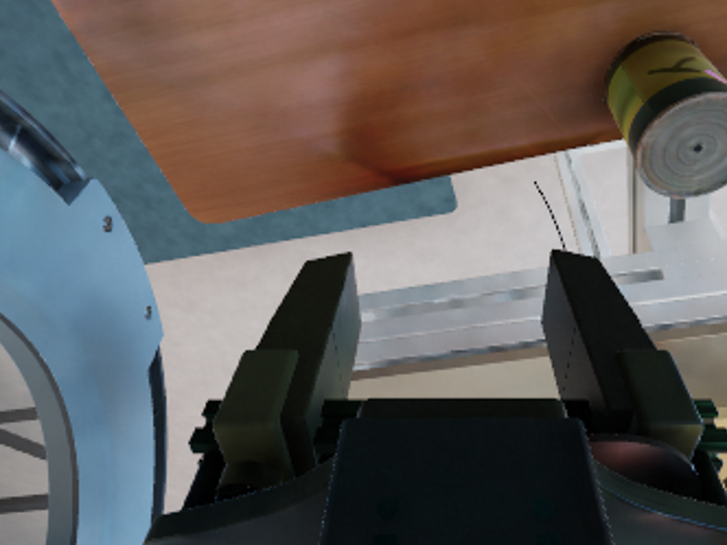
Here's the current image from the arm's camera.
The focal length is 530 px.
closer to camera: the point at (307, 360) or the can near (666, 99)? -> The point at (307, 360)
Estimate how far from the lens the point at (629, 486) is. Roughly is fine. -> 7 cm
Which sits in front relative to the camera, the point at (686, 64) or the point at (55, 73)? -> The point at (686, 64)
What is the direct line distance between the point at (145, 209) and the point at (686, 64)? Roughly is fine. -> 129 cm
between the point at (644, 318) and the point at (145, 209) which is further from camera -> The point at (145, 209)
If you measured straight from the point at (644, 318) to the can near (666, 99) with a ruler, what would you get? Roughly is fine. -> 12 cm
